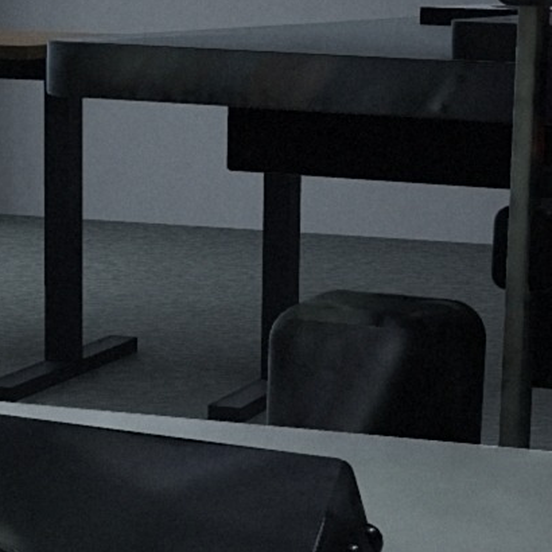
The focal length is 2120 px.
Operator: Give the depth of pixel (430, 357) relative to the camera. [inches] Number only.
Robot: 24.5
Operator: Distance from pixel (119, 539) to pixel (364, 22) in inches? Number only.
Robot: 31.0
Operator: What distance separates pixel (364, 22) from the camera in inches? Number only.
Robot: 41.0
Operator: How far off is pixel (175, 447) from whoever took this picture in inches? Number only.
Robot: 11.7
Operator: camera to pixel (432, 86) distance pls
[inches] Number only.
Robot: 27.1
